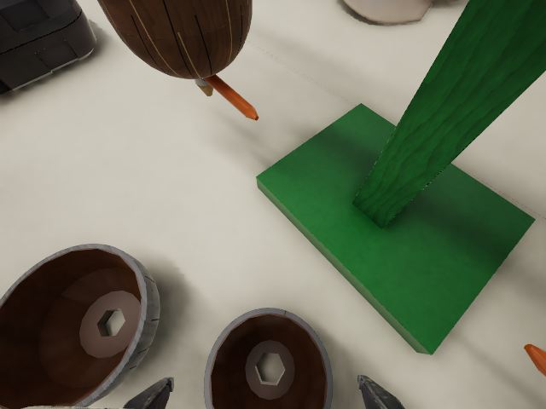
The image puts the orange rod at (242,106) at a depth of 131 mm.
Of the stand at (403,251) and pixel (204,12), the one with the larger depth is the stand at (403,251).
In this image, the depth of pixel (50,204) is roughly 194 mm.
